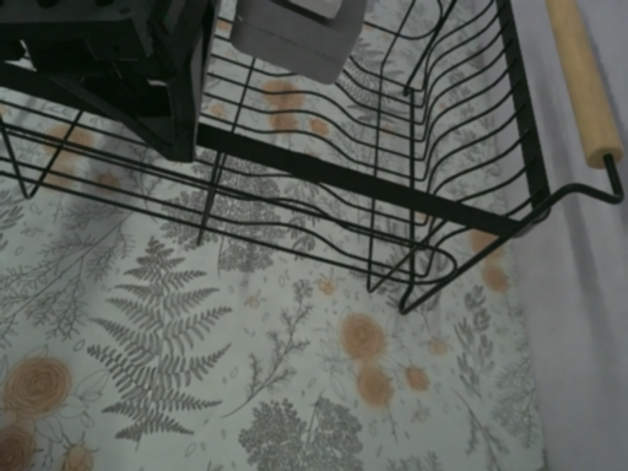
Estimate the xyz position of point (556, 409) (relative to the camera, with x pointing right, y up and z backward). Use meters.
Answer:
(0.194, -0.139, -0.401)

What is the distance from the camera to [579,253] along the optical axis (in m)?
0.414

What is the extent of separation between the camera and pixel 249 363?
37.6 centimetres

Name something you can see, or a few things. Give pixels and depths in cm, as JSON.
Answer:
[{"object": "black wire dish rack", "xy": [585, 99], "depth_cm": 29.3}]

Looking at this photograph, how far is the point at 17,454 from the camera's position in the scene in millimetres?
308

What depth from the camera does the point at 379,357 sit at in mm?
407

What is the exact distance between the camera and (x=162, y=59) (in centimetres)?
16.0

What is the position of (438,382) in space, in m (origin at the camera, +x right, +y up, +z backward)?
(0.102, -0.120, -0.410)

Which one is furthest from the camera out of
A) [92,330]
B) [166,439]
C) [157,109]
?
[92,330]

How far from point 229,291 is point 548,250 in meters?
0.286

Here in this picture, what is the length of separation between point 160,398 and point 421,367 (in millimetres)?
206

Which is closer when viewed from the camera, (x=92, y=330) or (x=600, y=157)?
(x=600, y=157)

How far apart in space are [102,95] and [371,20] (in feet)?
1.740

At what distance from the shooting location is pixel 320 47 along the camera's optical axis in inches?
6.62

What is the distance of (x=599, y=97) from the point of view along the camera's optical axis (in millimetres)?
291

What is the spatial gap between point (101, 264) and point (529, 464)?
1.209 feet

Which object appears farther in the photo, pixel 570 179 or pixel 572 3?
pixel 570 179

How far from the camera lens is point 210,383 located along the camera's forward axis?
0.361 metres
